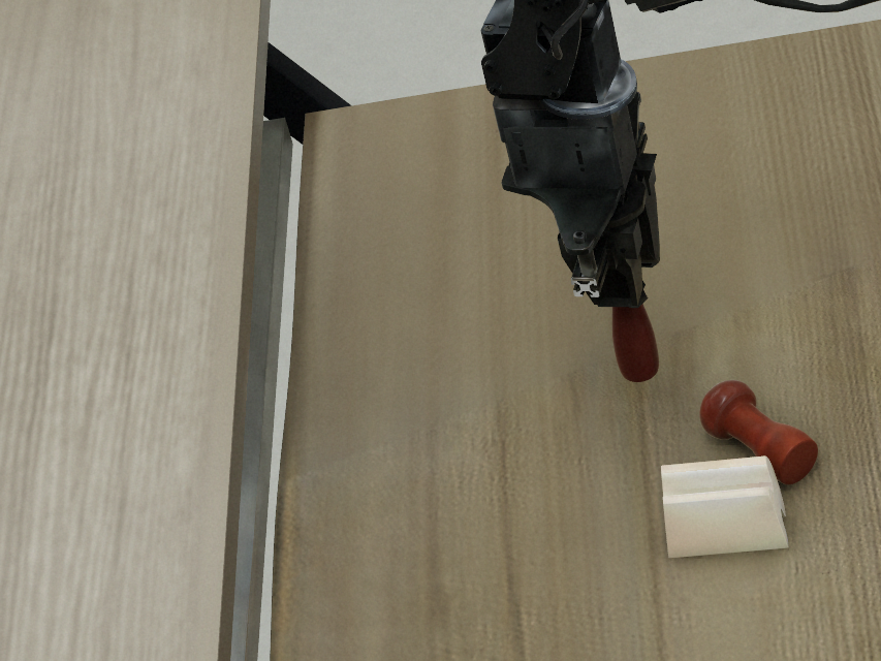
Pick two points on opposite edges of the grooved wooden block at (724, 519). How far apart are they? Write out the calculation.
Physical size ≈ 4.1 cm
Opposite edges: (719, 460), (728, 553)
Size in the image = √((728 − 719)² + (553 − 460)²) = 93 px
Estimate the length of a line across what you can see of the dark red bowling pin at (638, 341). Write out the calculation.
Physical size ≈ 1.8 cm
Opposite edges: (613, 346), (655, 339)
Size in the image = √((655 − 613)² + (346 − 339)²) = 43 px
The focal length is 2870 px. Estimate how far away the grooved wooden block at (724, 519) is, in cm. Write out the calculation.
Distance from the camera = focal length × physical size / size in the image = 2870 × 4.1 / 93 = 126.5 cm
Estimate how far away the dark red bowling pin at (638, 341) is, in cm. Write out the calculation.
Distance from the camera = focal length × physical size / size in the image = 2870 × 1.8 / 43 = 120.1 cm
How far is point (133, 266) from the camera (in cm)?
124.8
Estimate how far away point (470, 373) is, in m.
1.357
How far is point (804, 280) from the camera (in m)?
1.362
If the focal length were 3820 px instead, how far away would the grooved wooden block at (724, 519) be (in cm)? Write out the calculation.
Distance from the camera = focal length × physical size / size in the image = 3820 × 4.1 / 93 = 168.4 cm
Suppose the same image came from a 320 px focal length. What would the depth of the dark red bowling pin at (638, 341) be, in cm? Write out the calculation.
Distance from the camera = focal length × physical size / size in the image = 320 × 1.8 / 43 = 13.4 cm
